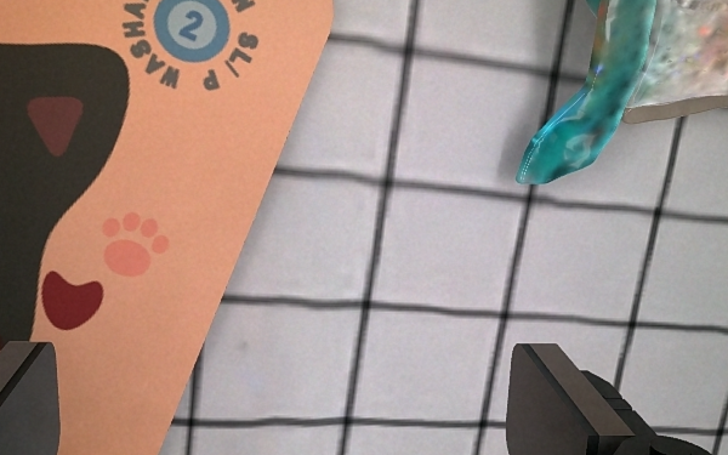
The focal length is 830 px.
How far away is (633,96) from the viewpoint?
0.244 meters

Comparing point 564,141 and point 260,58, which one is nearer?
point 260,58

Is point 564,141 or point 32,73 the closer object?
point 32,73

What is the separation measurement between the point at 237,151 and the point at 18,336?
78 millimetres

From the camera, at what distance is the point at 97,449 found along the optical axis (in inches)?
9.27

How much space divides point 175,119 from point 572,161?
0.116 meters

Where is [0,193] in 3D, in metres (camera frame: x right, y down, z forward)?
(-0.095, -0.009, 0.213)

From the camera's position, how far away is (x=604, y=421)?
0.388ft

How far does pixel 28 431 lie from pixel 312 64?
133 mm

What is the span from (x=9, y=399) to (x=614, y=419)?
0.285ft

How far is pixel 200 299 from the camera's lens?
0.235 m

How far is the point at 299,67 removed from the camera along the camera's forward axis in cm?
22.8

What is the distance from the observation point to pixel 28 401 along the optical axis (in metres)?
0.127

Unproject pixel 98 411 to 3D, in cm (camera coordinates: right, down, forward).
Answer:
(-7.6, 5.3, 23.3)

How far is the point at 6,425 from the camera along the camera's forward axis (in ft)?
0.383

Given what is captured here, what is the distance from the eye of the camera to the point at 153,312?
231 mm

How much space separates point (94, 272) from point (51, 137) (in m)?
0.038

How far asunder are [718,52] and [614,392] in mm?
142

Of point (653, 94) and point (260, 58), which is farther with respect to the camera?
point (653, 94)

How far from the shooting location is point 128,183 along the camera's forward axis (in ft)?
0.727

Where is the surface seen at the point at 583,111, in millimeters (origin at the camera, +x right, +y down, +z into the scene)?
(62, -33, 240)
